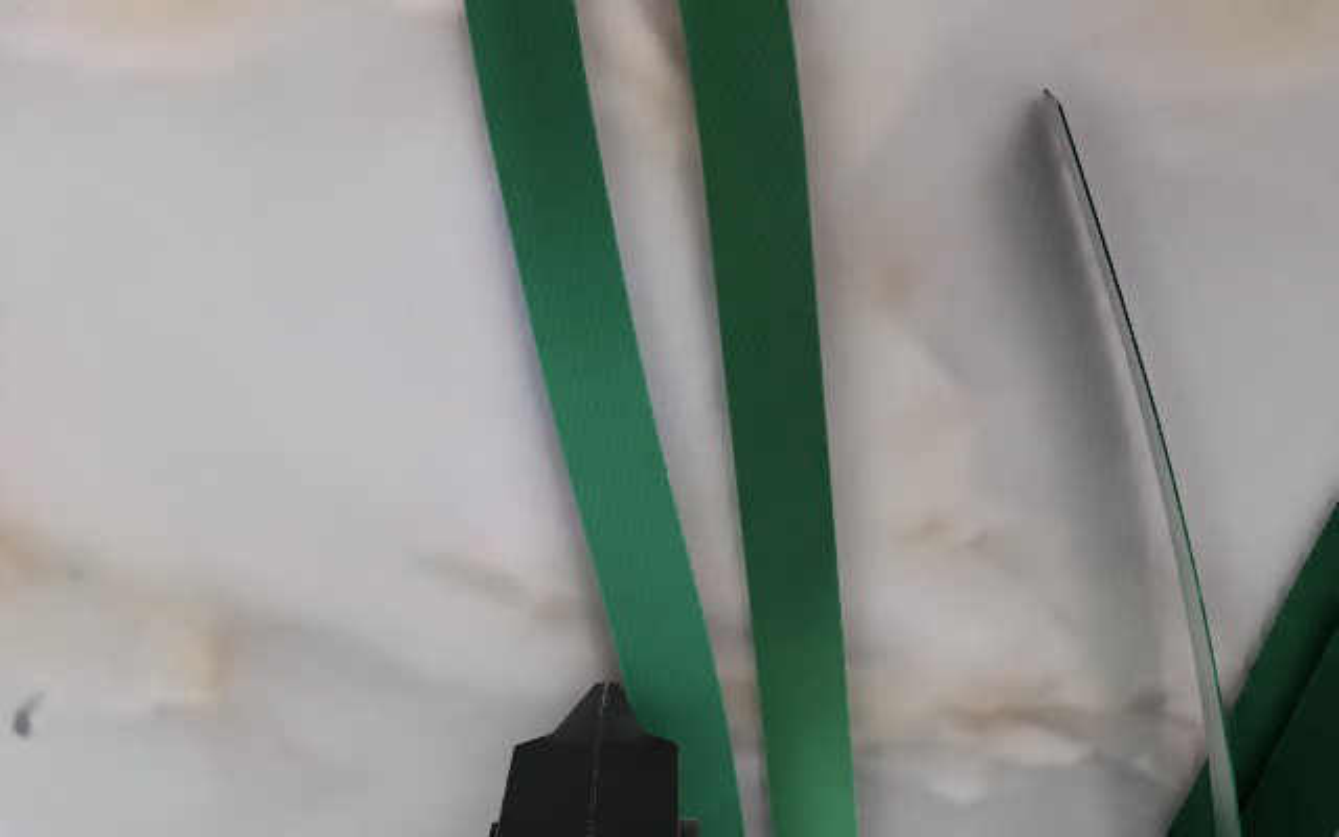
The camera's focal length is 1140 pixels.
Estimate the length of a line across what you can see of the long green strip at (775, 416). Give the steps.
Actual span ≈ 1.6 cm
Opposite edges: (730, 422), (826, 411)
Apparent span = √((826 − 730)² + (422 − 411)²) = 97 px
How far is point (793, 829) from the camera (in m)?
0.213
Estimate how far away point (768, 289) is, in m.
0.173
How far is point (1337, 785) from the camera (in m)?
0.202
